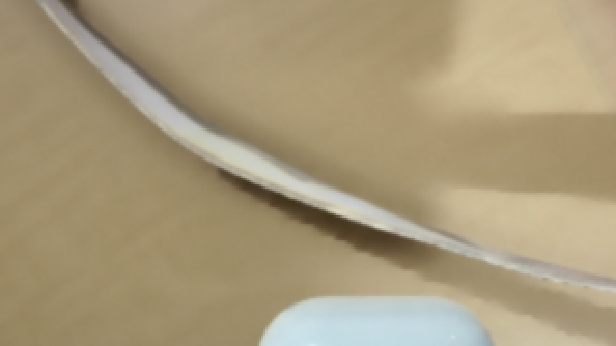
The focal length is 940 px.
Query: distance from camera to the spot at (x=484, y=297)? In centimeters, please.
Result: 28.3 cm
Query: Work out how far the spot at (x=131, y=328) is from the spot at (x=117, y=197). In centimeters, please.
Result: 4.0 cm
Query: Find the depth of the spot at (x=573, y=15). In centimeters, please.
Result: 27.6 cm
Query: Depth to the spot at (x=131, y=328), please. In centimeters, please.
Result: 29.4 cm
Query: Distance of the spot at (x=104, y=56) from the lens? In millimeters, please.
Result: 271 mm
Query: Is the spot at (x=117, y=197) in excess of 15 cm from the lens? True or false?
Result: true
